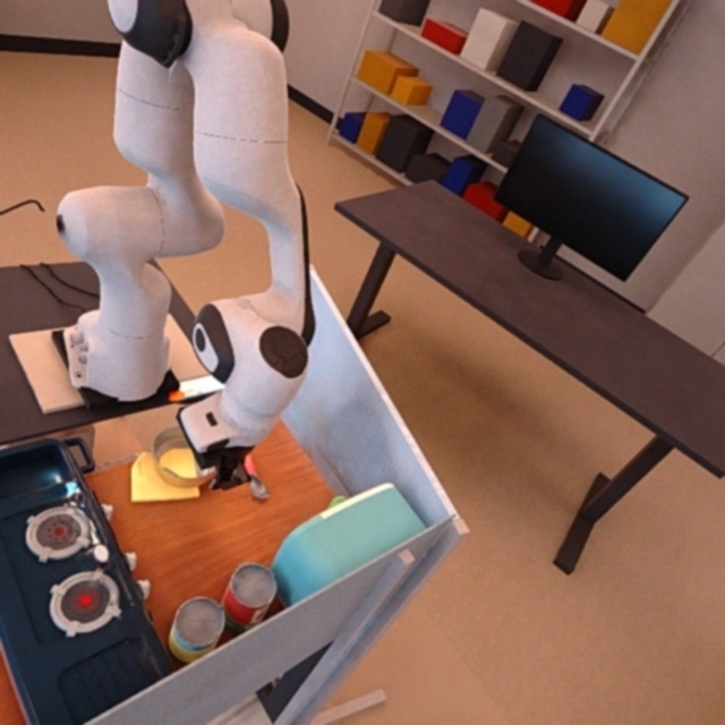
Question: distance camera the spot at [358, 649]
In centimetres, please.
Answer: 112.6 cm

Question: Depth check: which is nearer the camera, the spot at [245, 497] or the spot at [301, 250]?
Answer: The spot at [301, 250]

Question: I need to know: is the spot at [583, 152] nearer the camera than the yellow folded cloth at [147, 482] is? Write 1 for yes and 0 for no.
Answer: 0

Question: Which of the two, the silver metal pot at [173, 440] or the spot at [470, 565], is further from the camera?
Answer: The spot at [470, 565]

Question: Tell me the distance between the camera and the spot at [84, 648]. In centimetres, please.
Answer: 71.0 cm

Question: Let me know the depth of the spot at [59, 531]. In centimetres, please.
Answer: 80.2 cm

